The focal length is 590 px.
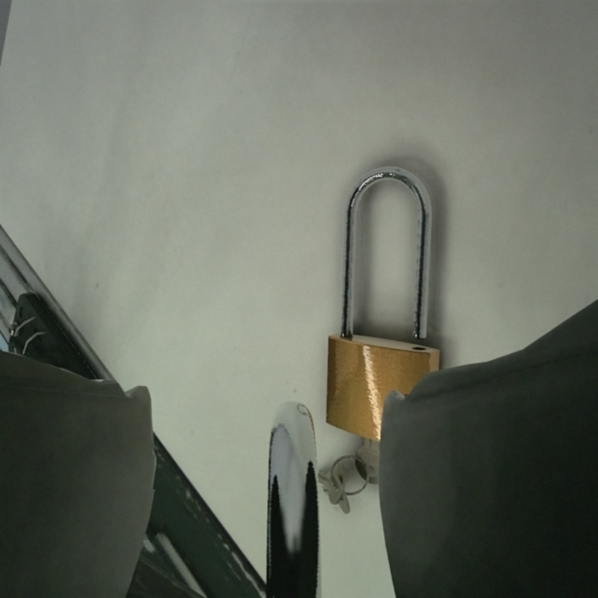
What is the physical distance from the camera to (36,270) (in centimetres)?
52.5

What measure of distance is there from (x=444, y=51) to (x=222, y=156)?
147mm

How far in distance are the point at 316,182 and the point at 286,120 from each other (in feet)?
0.13

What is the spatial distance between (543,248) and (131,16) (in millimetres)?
318

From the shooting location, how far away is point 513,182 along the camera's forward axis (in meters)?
0.24

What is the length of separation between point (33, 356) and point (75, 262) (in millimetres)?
89

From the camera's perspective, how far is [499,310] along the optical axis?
24.7 cm

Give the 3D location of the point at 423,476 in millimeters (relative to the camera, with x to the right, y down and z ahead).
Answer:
(14, 19, 65)

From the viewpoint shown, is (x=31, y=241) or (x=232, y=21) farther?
(x=31, y=241)

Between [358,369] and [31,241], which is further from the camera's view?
[31,241]

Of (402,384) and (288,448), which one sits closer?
(288,448)

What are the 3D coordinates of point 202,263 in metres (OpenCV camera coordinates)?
(-0.060, -0.022, 0.372)

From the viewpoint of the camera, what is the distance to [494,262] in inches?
9.70

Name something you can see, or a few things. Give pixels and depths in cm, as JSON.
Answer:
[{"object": "brass padlock", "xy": [349, 395], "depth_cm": 28.0}]

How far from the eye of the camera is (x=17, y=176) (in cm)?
53.5

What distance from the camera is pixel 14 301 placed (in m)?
0.57

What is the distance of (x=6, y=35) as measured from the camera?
52.6 cm

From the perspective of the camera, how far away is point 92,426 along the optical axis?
0.212 feet
